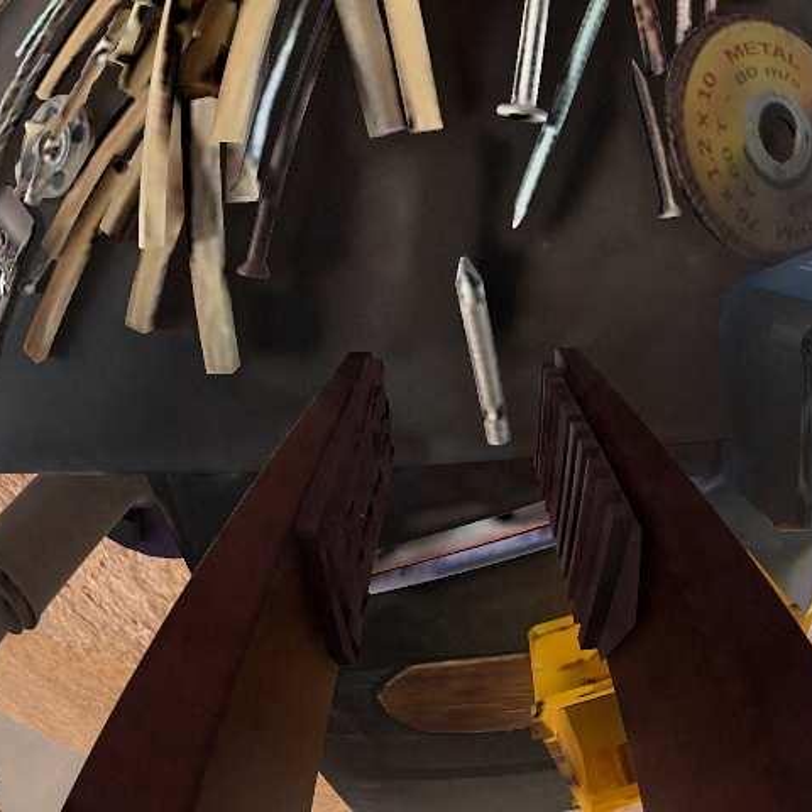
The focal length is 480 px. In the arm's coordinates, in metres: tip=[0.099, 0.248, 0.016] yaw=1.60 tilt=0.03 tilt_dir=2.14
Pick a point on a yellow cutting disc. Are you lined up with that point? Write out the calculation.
Yellow cutting disc: at (745, 54)
Going straight down, the gripper lands at: (455, 338)
Error right in the picture ~ 0.078 m
Error up in the picture ~ 0.082 m
Picture right, in the arm's axes = (cos(yaw), sin(yaw)) = (cos(1.60), sin(1.60)) = (-0.029, 1.000)
Picture up, in the arm's axes = (-sin(yaw), cos(yaw)) = (-1.000, -0.029)
Move = error right * picture right + error up * picture up = 0.078 * (-0.029, 1.000) + 0.082 * (-1.000, -0.029) = (-0.084, 0.076) m
Target = tip + move = (0.099, 0.248) + (-0.084, 0.076) = (0.015, 0.324) m
Distance to move = sqrt((-0.084)**2 + 0.076**2) = 0.113 m
Lined up (within 0.02 m)? 0.113 >= 0.02, so no
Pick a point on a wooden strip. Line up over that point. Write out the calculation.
Wooden strip: at (215, 312)
Going straight down, the gripper lands at: (455, 338)
Error right in the picture ~ -0.061 m
Error up in the picture ~ 0.013 m
Picture right, in the arm's axes = (cos(yaw), sin(yaw)) = (cos(1.60), sin(1.60)) = (-0.029, 1.000)
Picture up, in the arm's axes = (-sin(yaw), cos(yaw)) = (-1.000, -0.029)
Move = error right * picture right + error up * picture up = -0.061 * (-0.029, 1.000) + 0.013 * (-1.000, -0.029) = (-0.011, -0.061) m
Target = tip + move = (0.099, 0.248) + (-0.011, -0.061) = (0.088, 0.187) m
Distance to move = sqrt((-0.011)**2 + (-0.061)**2) = 0.062 m
Already lined up (within 0.02 m)? 0.062 >= 0.02, so no
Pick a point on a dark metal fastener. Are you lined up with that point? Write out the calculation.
Dark metal fastener: at (264, 225)
Going straight down, the gripper lands at: (455, 338)
Error right in the picture ~ -0.045 m
Error up in the picture ~ 0.032 m
Picture right, in the arm's axes = (cos(yaw), sin(yaw)) = (cos(1.60), sin(1.60)) = (-0.029, 1.000)
Picture up, in the arm's axes = (-sin(yaw), cos(yaw)) = (-1.000, -0.029)
Move = error right * picture right + error up * picture up = -0.045 * (-0.029, 1.000) + 0.032 * (-1.000, -0.029) = (-0.031, -0.046) m
Target = tip + move = (0.099, 0.248) + (-0.031, -0.046) = (0.068, 0.202) m
Distance to move = sqrt((-0.031)**2 + (-0.046)**2) = 0.055 m
Lined up (within 0.02 m)? 0.055 >= 0.02, so no
